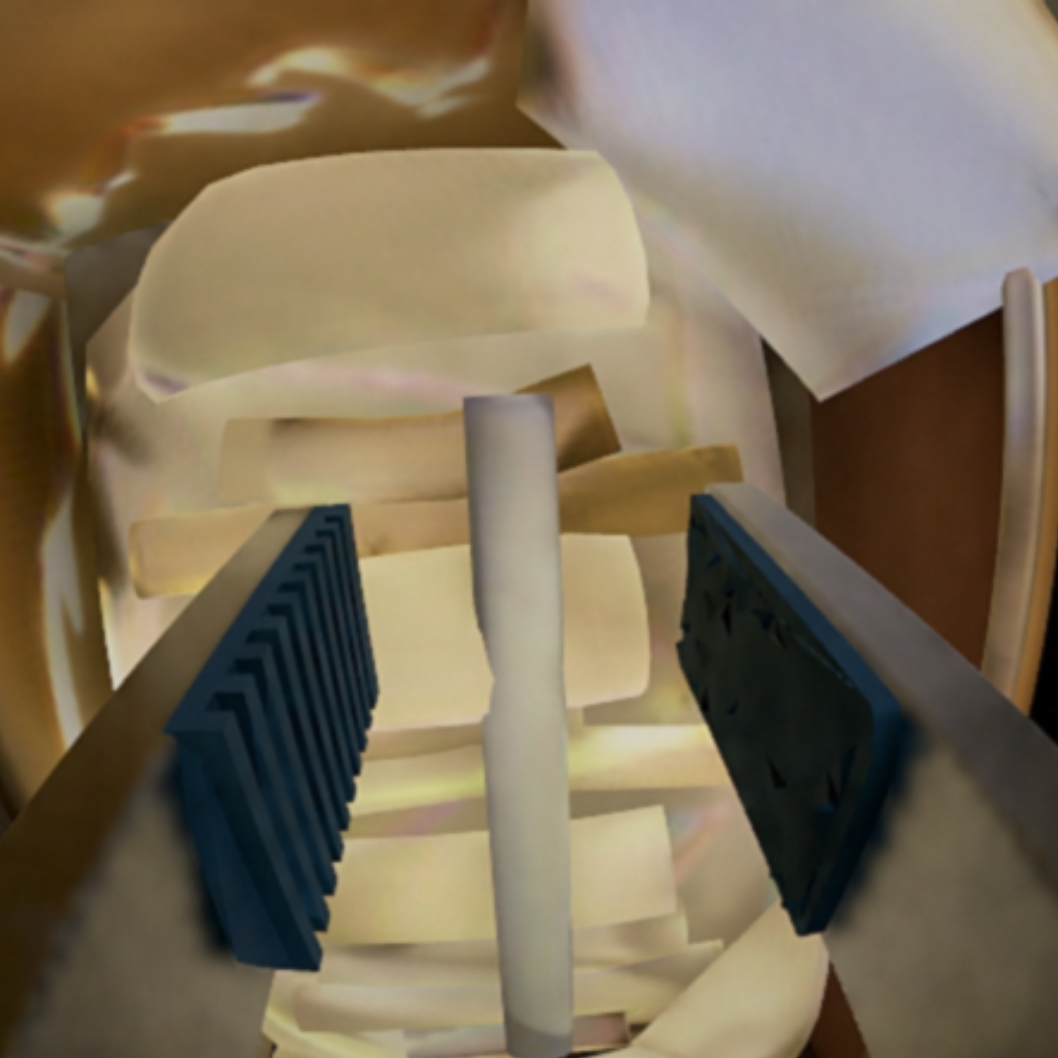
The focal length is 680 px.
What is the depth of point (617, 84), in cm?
9.9
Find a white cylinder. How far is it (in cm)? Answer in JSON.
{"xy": [538, 985], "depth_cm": 13.2}
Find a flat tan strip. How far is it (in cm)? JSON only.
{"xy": [380, 445], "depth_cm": 12.2}
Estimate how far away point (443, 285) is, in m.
0.092
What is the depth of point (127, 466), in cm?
14.4
